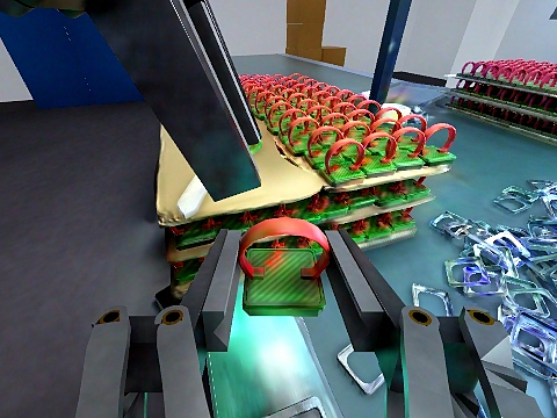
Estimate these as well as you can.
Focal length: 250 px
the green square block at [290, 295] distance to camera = 0.136 m
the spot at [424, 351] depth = 0.066 m
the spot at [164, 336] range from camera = 0.067 m
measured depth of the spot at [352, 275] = 0.105 m
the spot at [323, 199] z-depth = 0.356 m
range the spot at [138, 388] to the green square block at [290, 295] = 0.078 m
